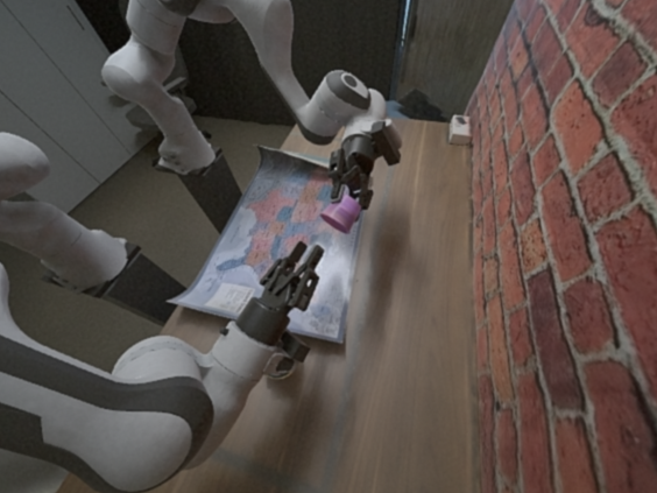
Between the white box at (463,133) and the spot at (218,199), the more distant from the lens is the spot at (218,199).
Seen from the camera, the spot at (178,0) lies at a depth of 48 cm.
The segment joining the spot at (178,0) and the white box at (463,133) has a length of 93 cm.
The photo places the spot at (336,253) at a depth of 73 cm.
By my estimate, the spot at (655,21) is 28 cm from the camera.
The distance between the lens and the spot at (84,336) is 156 cm.
